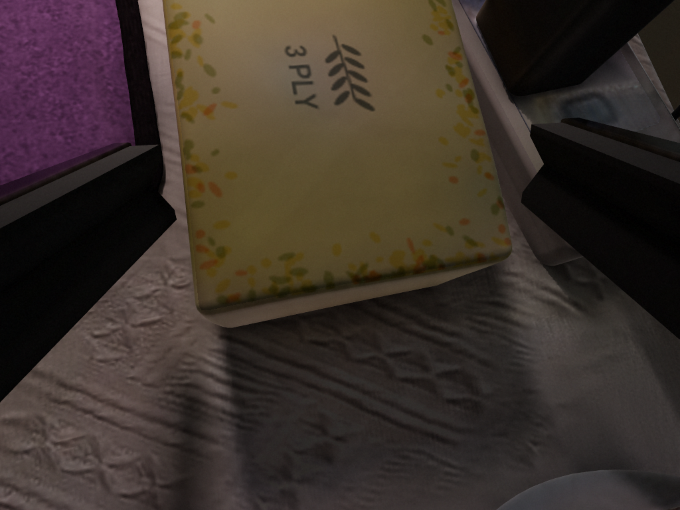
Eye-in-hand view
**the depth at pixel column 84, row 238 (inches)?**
Approximately 3.2 inches.

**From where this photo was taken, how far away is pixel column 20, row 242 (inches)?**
2.4 inches.

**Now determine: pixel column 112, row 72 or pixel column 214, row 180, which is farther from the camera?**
It would be pixel column 112, row 72.

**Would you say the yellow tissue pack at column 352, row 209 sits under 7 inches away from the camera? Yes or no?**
yes

